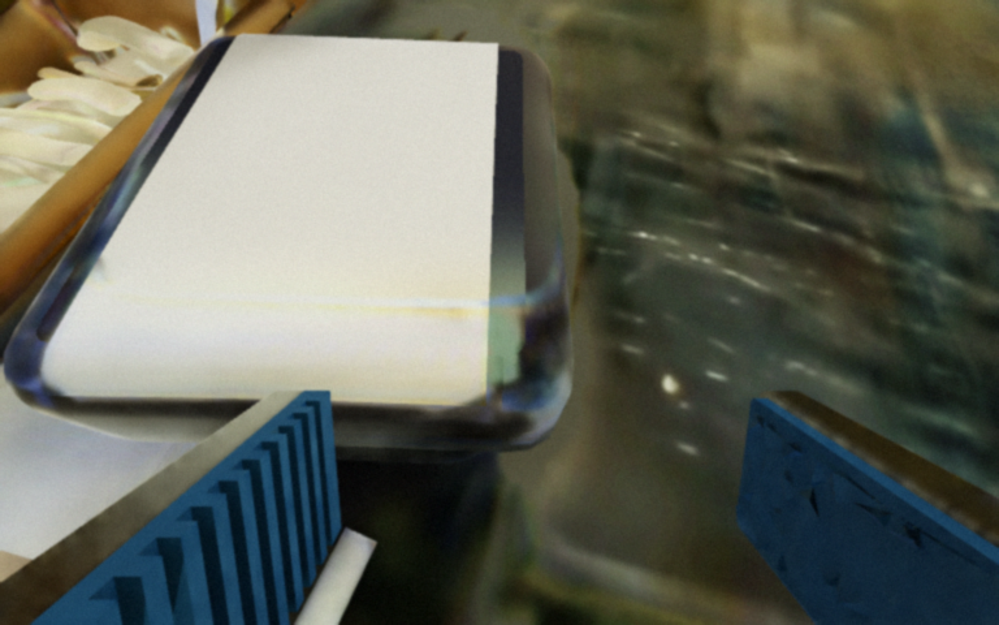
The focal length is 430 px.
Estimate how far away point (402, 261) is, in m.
0.120
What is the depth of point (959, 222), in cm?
28.3
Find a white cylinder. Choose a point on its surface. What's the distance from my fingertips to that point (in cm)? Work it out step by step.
Where the fingertips would meet: at (535, 462), depth ≈ 6.9 cm
White cylinder: at (349, 555), depth ≈ 17.1 cm
Forward = object depth − fingertip depth = 17.1 − 6.9 = 10.2 cm
Right of the fingertips ≈ -6.5 cm
Down from the fingertips ≈ 7.2 cm
Straight-line distance = √(forward² + right² + down²) = √(10.2² + (-6.5)² + 7.2²) = 14.1 cm
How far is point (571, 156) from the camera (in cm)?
30.4
